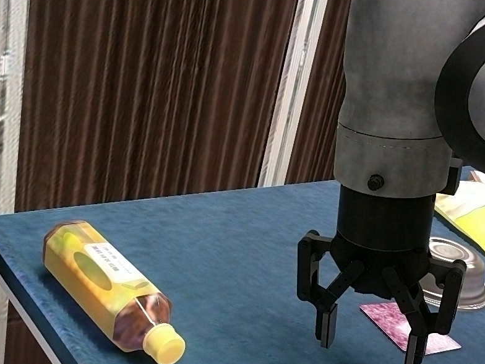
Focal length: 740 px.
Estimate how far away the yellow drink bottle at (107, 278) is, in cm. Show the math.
True span ≈ 6.1 cm
Edges: (80, 306), (126, 260)
Span in the image = √((126 - 80)² + (306 - 260)²) = 65 px
Distance = focal length × true span / span in the image = 740 × 6.1 / 65 = 69.4 cm
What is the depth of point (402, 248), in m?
0.578
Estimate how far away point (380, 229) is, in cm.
57.3
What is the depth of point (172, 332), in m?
0.635
